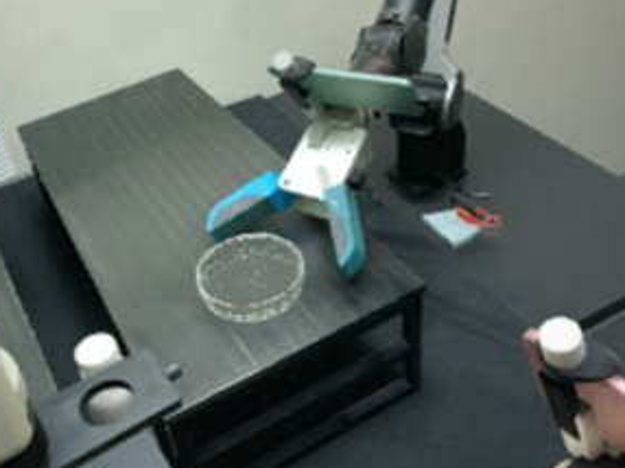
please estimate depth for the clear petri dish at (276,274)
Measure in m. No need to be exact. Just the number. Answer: 0.65
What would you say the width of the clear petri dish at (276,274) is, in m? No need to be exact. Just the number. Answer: 0.10
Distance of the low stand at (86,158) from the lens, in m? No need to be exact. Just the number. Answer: 0.90
